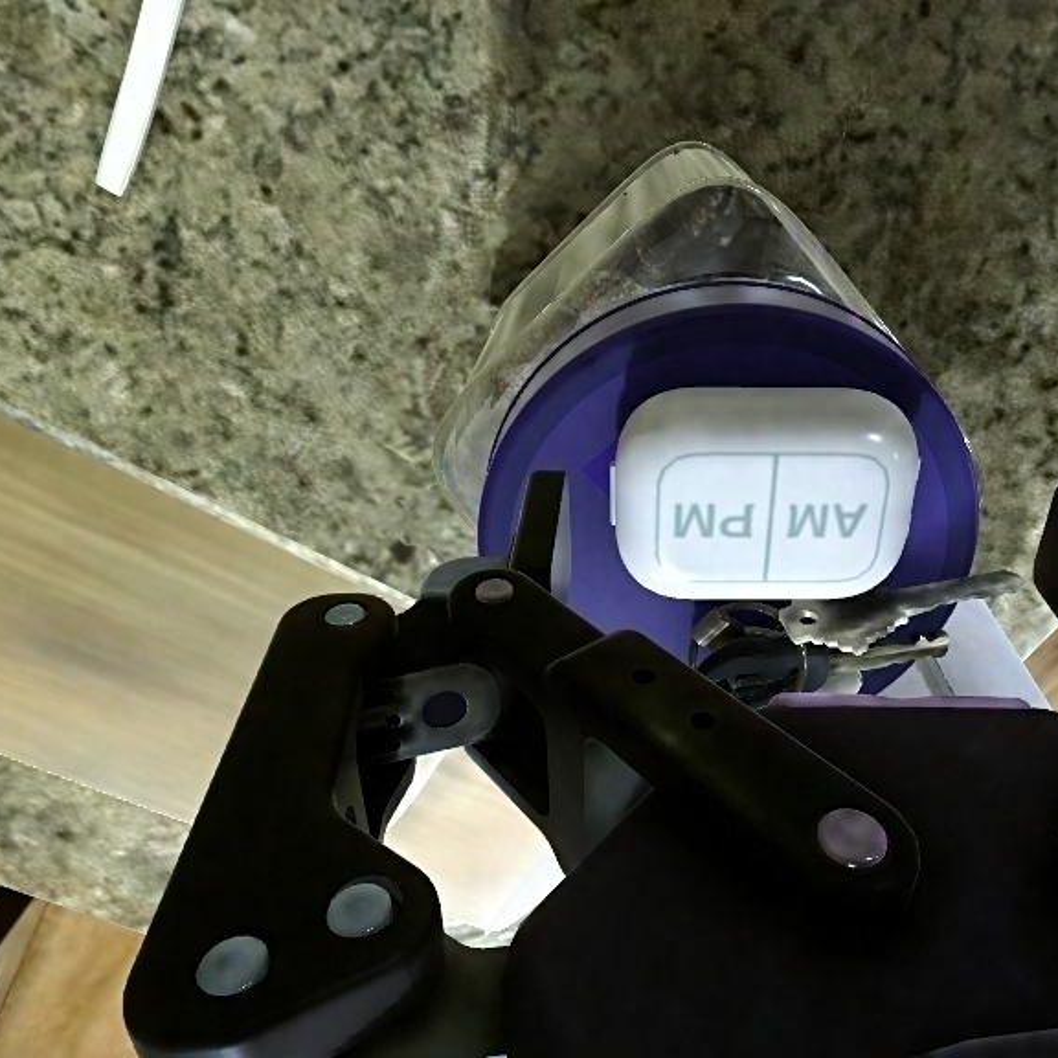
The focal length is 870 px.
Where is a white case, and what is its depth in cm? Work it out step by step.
Location: (675, 507)
Endpoints: (609, 493), (914, 493)
Size in pixels = 914 - 609 = 305 px
Real size ≈ 5.9 cm
Distance = focal length × real size / size in pixels = 870 × 5.9 / 305 = 16.8 cm
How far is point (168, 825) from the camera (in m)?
0.62
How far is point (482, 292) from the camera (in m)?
0.34
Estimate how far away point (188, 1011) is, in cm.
6.4
